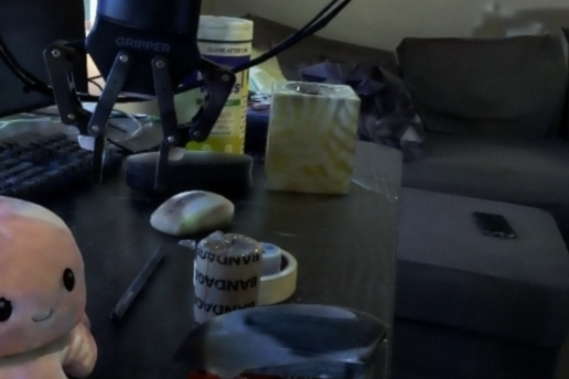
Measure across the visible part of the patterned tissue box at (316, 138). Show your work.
Actual size ≈ 11.5 cm
Edge pixels: (268, 134), (356, 142)
Size in pixels = √((356 − 268)² + (142 − 134)²) = 88 px
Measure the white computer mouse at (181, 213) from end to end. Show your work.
Actual size ≈ 9.3 cm
Edge pixels: (150, 220), (232, 204)
Size in pixels = √((232 − 150)² + (220 − 204)²) = 84 px
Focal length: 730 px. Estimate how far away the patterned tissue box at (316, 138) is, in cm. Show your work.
Distance = focal length × actual size / size in pixels = 730 × 11.5 / 88 = 95.4 cm
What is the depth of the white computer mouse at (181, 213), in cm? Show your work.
Distance = focal length × actual size / size in pixels = 730 × 9.3 / 84 = 80.8 cm
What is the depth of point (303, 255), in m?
0.754
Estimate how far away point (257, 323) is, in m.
0.456
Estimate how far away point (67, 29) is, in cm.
100.7
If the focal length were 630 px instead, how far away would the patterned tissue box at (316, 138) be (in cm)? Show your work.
Distance = focal length × actual size / size in pixels = 630 × 11.5 / 88 = 82.3 cm
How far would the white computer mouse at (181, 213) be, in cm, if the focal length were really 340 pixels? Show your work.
Distance = focal length × actual size / size in pixels = 340 × 9.3 / 84 = 37.6 cm
